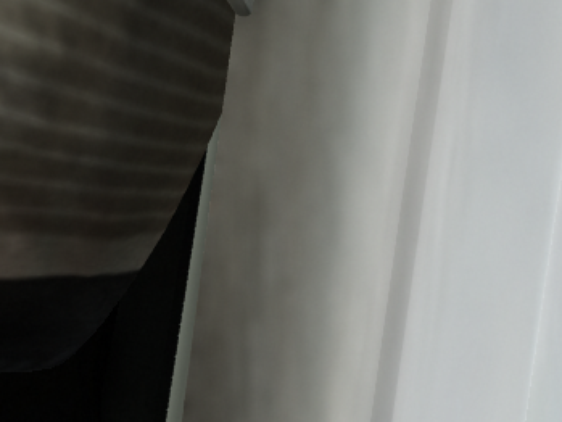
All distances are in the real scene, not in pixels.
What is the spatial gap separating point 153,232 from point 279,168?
9.1cm

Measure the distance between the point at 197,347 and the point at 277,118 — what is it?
0.097 feet

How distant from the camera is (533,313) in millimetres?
158

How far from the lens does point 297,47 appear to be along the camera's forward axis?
12.3cm

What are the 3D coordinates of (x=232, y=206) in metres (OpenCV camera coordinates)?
(-0.006, 0.000, 0.127)

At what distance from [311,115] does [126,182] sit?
68 millimetres

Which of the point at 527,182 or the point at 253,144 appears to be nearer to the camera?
the point at 253,144

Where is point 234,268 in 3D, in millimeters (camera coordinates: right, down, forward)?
(-6, 7, 126)

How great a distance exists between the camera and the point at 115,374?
1.029 feet

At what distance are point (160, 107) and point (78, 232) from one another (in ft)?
0.085

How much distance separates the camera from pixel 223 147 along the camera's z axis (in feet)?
0.419

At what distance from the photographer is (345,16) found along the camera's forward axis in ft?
0.403

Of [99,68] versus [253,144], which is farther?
[99,68]

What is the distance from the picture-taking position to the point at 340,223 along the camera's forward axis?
0.125m

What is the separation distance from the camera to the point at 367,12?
0.405ft

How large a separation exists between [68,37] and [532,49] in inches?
2.50

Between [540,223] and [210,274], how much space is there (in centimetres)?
5.4

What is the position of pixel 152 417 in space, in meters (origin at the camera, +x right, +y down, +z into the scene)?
(-0.037, 0.059, 0.302)

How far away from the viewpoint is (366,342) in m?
0.129

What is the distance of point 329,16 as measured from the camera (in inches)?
4.84
